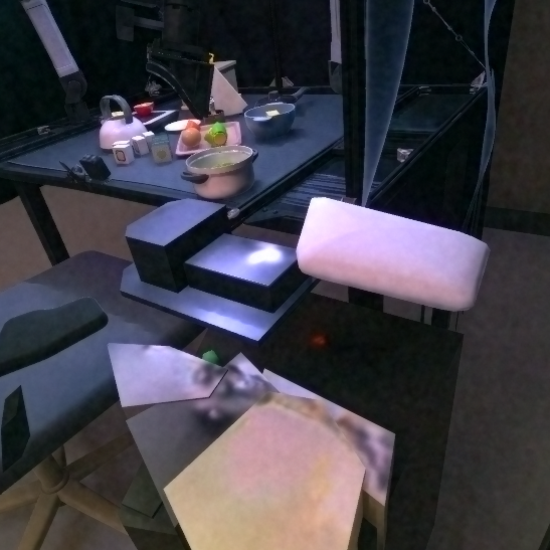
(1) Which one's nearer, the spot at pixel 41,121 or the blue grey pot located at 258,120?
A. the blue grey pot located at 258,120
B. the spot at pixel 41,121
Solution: A. the blue grey pot located at 258,120
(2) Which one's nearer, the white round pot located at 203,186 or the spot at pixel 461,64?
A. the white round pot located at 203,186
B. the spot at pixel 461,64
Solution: A. the white round pot located at 203,186
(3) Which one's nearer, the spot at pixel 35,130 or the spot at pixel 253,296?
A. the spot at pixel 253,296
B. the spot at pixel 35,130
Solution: A. the spot at pixel 253,296
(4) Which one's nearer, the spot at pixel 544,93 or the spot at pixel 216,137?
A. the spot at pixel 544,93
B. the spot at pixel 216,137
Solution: B. the spot at pixel 216,137
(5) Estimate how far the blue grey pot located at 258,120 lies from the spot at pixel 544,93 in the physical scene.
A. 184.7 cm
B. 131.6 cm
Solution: B. 131.6 cm
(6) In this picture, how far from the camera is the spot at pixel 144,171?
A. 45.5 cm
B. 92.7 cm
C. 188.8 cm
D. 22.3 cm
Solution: B. 92.7 cm
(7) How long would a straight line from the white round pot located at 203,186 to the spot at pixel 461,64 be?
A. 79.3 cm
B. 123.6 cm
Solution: A. 79.3 cm
